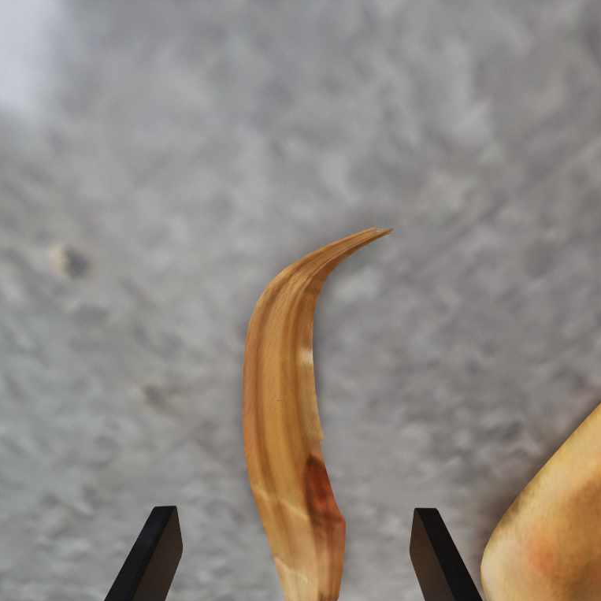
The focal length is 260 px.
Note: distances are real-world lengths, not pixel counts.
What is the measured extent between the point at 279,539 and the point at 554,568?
0.403ft

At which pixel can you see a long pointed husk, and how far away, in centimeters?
(286, 492), 12.6 centimeters

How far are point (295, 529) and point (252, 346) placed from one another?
102 mm

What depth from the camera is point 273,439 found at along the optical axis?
0.12 meters

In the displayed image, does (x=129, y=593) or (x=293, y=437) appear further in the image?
(x=293, y=437)

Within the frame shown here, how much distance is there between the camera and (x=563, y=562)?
113 mm

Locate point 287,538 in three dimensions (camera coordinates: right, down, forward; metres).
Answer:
(-0.007, 0.122, 0.133)

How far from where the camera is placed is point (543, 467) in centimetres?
12.6

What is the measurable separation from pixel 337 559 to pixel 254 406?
0.10m

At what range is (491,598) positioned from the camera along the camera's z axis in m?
0.13

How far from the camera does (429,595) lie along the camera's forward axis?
0.08 metres

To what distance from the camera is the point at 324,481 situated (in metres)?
0.13

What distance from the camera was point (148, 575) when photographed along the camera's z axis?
0.07m

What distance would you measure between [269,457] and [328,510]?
1.88 inches

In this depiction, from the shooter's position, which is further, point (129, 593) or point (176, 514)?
point (176, 514)

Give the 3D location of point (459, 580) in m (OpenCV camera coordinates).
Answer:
(0.041, 0.072, 0.067)

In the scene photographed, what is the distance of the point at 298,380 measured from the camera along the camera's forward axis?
0.12 m

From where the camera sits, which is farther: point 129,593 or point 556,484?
point 556,484
